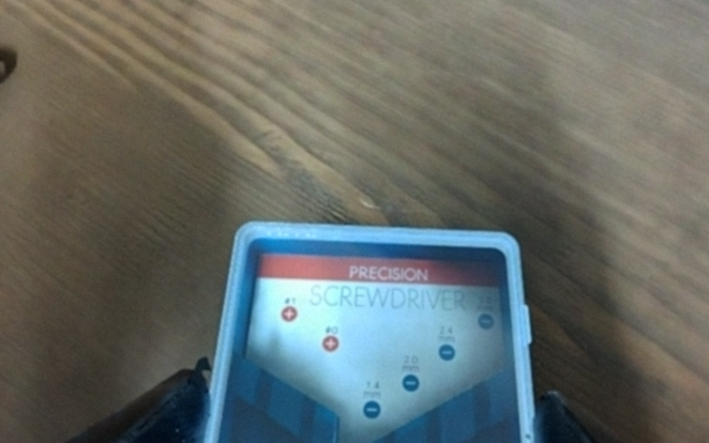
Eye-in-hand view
**Determine whether point <685, 32> is located at a distance greater than 0.1 m from the camera.**
Yep

**Camera-wise, point <292, 10> or point <477, 162>, which is closer?**
Point <477, 162>

**Point <78, 42> is how far from the camera?**
0.22 m

**From the camera, how far is point <677, 133>?**
0.20 m

**What's the distance to point <5, 335> from the camera position?**
0.16 m

**Need depth of point <623, 207> from the camera.**
0.18 m

